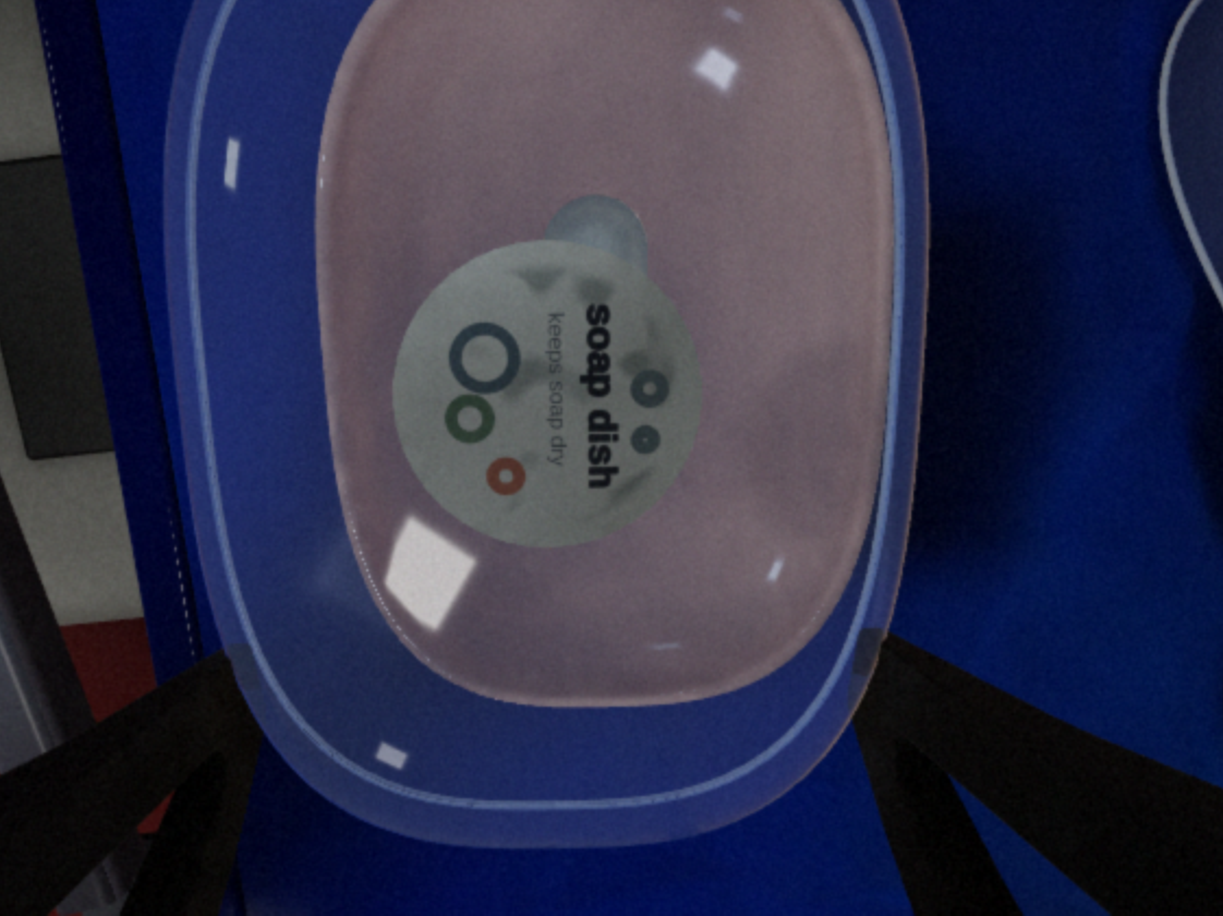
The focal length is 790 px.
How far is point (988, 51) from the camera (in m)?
0.153
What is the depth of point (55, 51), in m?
0.156
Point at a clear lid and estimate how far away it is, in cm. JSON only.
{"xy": [384, 428], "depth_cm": 9.2}
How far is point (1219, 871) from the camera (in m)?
0.054
